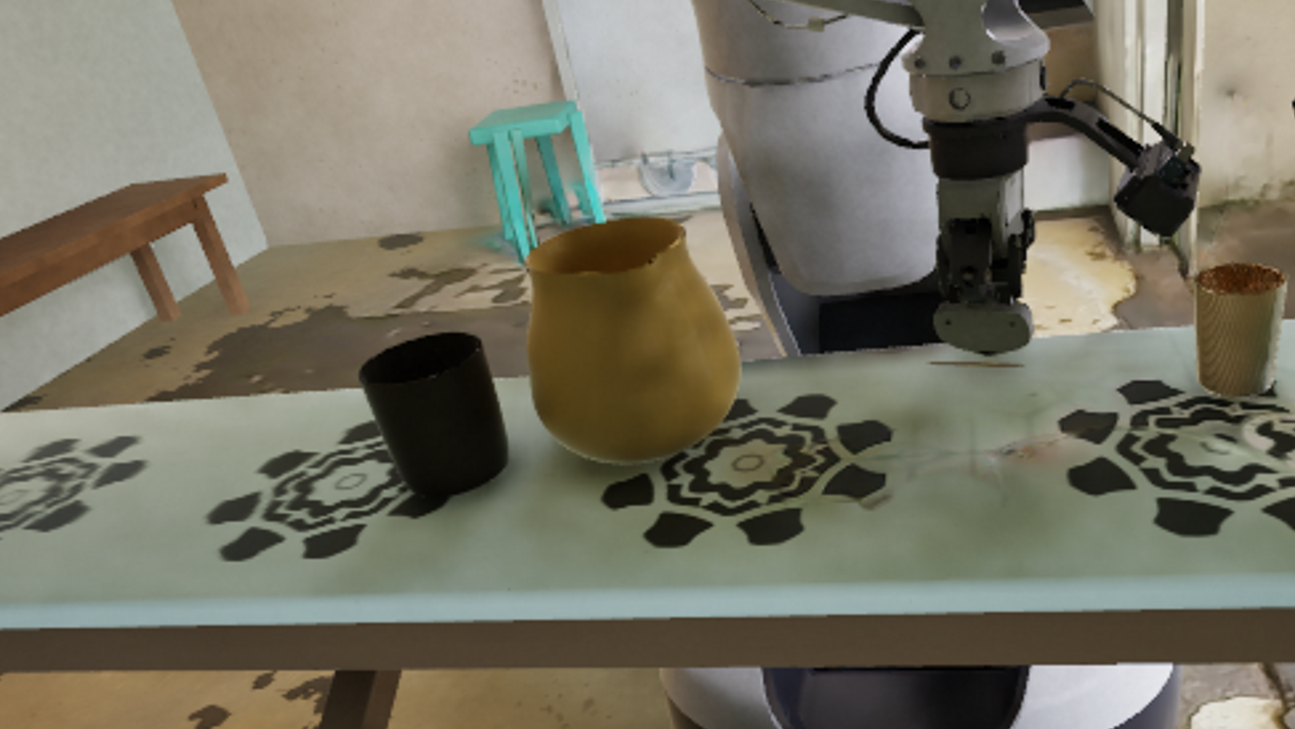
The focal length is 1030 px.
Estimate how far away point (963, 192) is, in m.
0.59
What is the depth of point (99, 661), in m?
0.61
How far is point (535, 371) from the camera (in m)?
0.61
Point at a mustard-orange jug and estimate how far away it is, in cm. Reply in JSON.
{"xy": [628, 312], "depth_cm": 57.8}
